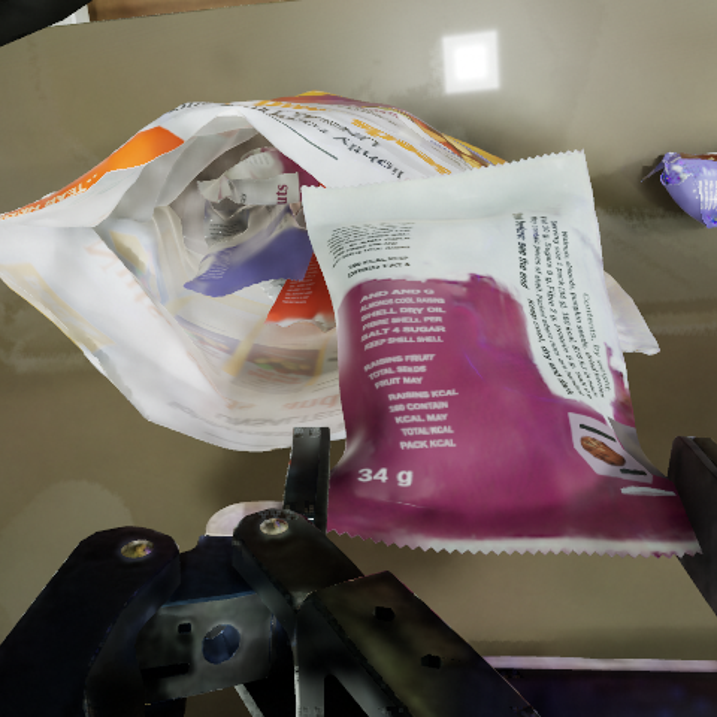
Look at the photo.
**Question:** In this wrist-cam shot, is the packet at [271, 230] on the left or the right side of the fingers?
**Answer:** Left

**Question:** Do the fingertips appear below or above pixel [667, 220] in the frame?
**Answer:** Below

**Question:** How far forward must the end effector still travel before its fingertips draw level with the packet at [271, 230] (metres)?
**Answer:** 0.309 m

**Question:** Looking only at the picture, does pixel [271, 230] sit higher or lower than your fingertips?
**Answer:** Higher

